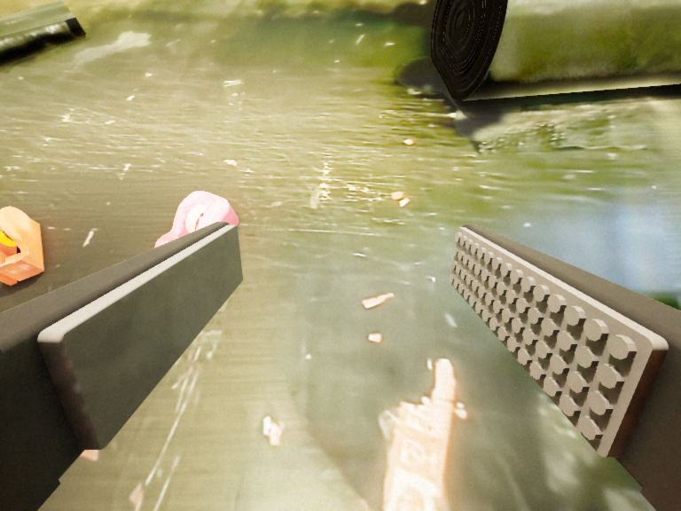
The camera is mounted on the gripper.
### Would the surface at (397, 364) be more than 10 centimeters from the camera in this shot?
Yes

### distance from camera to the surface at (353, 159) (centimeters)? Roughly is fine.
45 centimeters

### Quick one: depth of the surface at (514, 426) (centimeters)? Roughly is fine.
27 centimeters

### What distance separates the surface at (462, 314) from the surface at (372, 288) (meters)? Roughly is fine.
0.11 meters

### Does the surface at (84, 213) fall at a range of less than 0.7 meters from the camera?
Yes

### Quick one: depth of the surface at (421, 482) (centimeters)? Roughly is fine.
25 centimeters

